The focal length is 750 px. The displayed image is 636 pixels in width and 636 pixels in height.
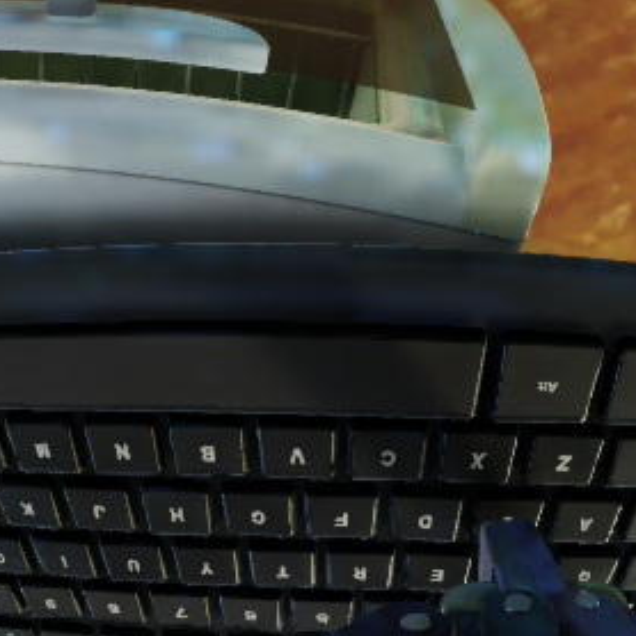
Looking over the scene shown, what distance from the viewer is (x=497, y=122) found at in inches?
5.54

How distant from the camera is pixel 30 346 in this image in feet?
0.48

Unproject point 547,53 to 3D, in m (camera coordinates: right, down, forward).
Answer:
(0.101, -0.124, 0.320)

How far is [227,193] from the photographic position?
145 millimetres

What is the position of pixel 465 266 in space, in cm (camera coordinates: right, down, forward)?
(2.7, -1.0, 13.8)

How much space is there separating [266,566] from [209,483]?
0.03 meters

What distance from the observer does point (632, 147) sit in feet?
1.13

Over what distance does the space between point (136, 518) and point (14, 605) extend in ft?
0.19

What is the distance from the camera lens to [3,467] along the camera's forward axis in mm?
164

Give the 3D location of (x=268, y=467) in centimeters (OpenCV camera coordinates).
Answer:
(-1.1, 3.2, 15.9)

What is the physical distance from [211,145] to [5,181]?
4.4 cm

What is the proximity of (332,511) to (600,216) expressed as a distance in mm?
266

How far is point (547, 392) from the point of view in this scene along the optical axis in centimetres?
14.5

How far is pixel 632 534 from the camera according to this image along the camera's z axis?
0.17 metres

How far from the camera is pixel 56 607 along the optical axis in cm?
19.1

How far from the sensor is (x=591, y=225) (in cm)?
37.2

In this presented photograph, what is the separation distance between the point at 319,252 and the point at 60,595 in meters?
0.12
